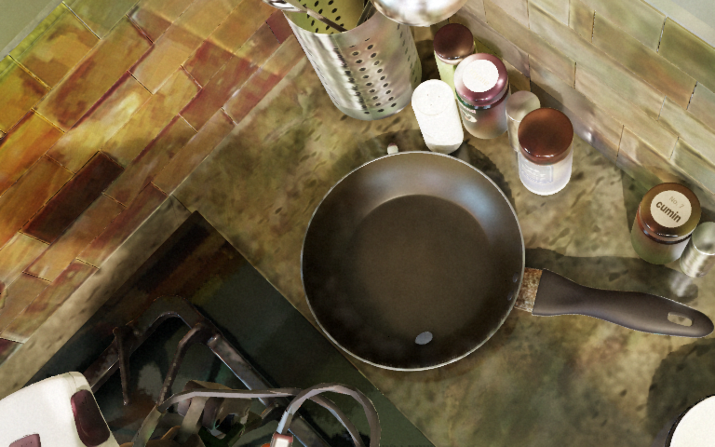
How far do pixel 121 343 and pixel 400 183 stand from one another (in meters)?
0.29

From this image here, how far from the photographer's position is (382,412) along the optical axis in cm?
81.3

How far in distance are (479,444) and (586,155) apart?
28.1 centimetres

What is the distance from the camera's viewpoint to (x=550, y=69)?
0.77 meters

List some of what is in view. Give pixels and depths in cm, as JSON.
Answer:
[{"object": "white spice shaker", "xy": [436, 109], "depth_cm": 79.2}, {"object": "dark pan", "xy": [380, 265], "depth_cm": 85.0}, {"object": "grate", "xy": [119, 346], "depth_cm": 82.1}]

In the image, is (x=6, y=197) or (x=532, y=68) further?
(x=532, y=68)

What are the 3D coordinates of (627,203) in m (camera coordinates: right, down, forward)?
(0.245, -0.018, 0.825)

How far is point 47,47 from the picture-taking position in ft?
2.18

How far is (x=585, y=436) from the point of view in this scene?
0.78 meters

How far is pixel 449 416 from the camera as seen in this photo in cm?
80.3

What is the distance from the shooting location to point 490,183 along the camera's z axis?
815 millimetres

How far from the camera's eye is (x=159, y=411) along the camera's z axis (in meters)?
0.50

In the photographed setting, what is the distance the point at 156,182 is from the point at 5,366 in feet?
0.79

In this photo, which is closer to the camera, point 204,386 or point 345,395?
point 204,386

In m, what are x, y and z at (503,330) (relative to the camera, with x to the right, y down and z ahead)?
(0.130, 0.095, 0.815)

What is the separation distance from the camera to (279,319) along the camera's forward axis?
0.86 metres

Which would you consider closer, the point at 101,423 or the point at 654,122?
the point at 101,423

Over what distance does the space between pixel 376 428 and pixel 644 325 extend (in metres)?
0.38
